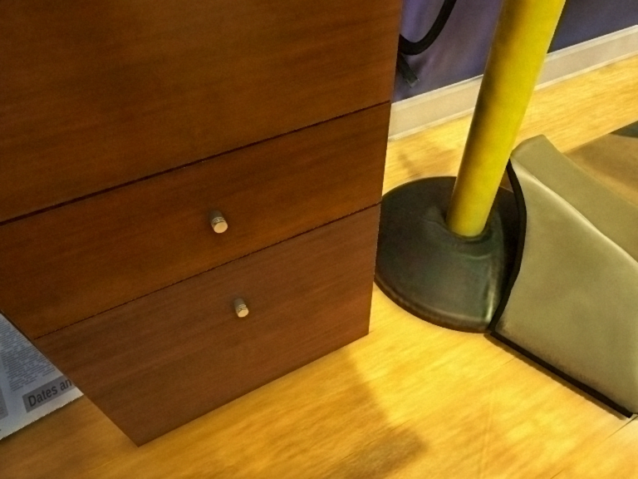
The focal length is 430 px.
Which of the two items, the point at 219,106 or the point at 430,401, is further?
the point at 430,401

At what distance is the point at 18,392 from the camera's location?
599 millimetres

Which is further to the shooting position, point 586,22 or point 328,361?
point 586,22

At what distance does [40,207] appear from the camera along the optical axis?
29.0 centimetres

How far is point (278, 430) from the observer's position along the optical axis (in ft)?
1.856

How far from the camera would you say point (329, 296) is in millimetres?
536

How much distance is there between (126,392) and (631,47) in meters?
1.515

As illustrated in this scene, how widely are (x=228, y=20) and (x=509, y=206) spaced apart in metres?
0.654

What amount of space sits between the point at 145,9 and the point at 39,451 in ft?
1.887

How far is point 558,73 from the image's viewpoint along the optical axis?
114.4 centimetres

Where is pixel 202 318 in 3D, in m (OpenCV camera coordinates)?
(-0.122, 0.082, 0.449)

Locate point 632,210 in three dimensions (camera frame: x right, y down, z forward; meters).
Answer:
(0.553, -0.051, 0.759)

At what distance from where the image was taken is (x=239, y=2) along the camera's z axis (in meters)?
0.265

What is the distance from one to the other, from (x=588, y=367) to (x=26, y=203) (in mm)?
647

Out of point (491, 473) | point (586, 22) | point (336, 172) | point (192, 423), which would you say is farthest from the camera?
point (586, 22)

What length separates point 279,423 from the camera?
22.50 inches

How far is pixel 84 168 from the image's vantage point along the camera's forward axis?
0.287 meters
